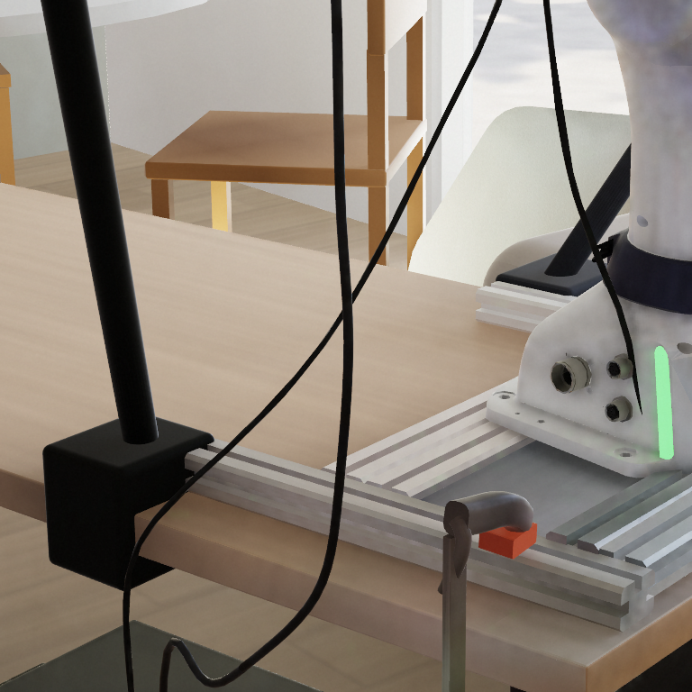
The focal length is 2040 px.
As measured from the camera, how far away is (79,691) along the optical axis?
204.9 cm

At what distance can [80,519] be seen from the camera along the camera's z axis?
1.394 meters

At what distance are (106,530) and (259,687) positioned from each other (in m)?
0.714

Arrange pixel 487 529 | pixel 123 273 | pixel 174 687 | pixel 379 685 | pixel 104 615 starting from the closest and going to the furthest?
pixel 487 529
pixel 123 273
pixel 174 687
pixel 379 685
pixel 104 615

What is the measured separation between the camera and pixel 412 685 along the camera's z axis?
101.42 inches

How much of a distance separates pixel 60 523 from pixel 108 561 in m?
0.049

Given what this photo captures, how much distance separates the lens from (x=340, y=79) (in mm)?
879

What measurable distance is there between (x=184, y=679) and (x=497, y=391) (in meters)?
0.720

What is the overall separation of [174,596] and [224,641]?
0.527 ft

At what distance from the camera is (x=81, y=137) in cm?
117.4

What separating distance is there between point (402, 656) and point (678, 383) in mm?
1372

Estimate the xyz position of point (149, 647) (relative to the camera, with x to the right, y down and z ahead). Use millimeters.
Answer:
(-206, 316, 2140)

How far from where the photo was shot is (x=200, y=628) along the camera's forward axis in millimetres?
2734

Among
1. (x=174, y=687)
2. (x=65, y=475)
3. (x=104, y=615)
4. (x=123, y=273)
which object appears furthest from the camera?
(x=104, y=615)

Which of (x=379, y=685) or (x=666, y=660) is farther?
(x=379, y=685)

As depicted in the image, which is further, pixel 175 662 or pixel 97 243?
pixel 175 662

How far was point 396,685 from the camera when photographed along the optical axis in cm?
257.7

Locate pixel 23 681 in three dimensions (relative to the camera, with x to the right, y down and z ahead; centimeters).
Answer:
(-32.7, 34.0, 207.1)

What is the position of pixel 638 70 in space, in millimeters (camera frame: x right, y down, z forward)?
(183, -173, 1281)

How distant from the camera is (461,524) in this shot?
1.172 m

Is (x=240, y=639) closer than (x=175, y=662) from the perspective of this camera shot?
No

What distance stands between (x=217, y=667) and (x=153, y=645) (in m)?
0.086

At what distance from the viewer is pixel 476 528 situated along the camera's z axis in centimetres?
118.0
